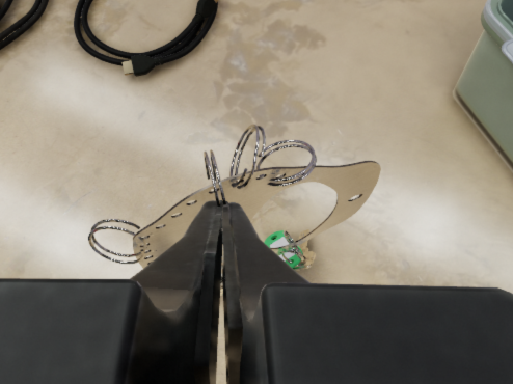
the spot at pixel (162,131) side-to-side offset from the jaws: left: 61 millimeters
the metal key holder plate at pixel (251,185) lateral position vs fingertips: right: 11 millimeters
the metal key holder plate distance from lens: 163 millimeters
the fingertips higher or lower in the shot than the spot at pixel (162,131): lower
